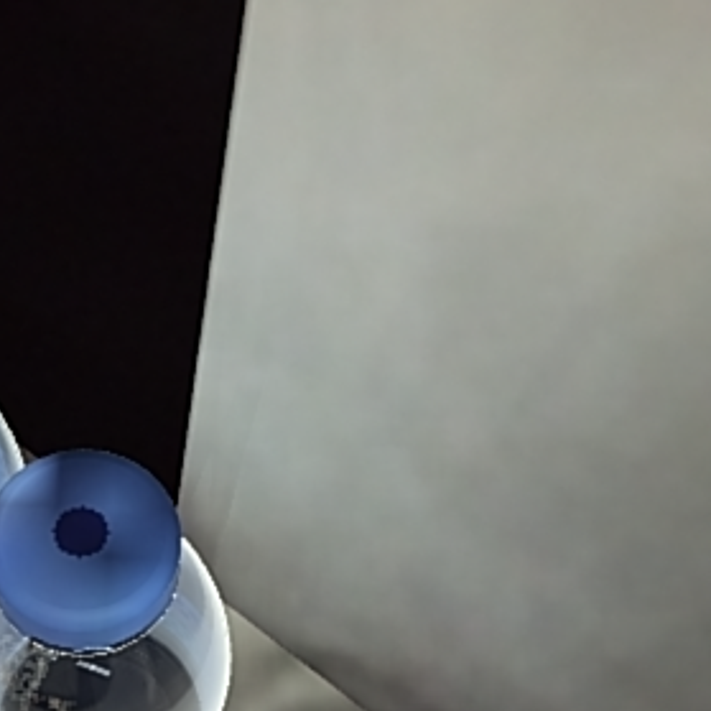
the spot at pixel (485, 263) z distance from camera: 13.9 centimetres
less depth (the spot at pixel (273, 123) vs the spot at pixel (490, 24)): the spot at pixel (490, 24)
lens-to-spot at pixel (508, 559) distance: 18.4 centimetres
